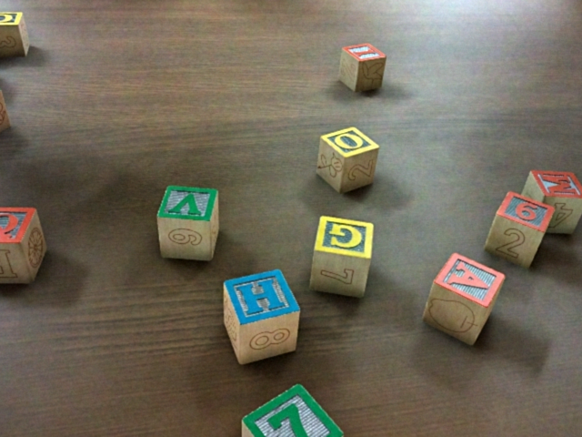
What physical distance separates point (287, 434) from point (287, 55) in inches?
16.50

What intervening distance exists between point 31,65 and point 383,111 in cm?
31.1

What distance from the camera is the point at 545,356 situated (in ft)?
0.969

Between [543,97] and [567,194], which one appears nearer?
[567,194]

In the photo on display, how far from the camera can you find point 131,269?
32.6cm

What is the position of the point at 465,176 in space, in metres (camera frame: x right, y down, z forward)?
(0.128, -0.031, 0.421)

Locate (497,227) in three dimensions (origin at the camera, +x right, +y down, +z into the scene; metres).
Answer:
(0.124, 0.005, 0.343)

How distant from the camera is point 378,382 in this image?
0.908 feet

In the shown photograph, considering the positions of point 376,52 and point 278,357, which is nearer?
point 278,357

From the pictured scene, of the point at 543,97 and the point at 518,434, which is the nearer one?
the point at 518,434

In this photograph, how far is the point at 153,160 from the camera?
410 mm

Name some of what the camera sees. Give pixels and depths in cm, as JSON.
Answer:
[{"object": "wooden block", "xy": [336, 266], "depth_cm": 30.7}]

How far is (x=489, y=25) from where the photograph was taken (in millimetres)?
669

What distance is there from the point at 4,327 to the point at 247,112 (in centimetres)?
25.5

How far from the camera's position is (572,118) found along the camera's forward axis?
502 millimetres

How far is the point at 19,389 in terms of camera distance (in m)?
0.263

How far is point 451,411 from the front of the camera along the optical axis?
267 mm

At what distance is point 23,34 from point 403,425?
0.467m
